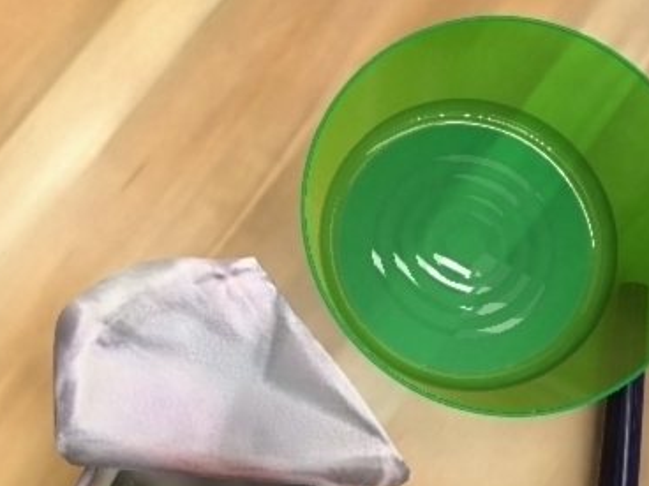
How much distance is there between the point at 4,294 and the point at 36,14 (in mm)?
98

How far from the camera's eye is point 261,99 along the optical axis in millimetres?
350

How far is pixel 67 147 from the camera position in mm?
337

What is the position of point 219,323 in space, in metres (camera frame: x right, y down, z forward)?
(-0.024, 0.018, 0.227)

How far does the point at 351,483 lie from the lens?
23.2cm

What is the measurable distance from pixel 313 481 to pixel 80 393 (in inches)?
2.25

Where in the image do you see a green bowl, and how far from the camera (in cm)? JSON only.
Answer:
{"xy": [427, 224], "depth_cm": 34.3}

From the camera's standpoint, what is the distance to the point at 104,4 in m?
0.351

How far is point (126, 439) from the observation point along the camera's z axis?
8.76 inches

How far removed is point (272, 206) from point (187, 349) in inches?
4.85

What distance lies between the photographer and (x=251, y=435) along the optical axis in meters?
0.226

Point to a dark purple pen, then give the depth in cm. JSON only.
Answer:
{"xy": [618, 404], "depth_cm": 33.3}

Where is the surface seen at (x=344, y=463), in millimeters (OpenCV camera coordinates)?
(4, 51, 229)

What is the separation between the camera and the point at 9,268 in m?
0.325

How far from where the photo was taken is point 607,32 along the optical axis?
0.373m
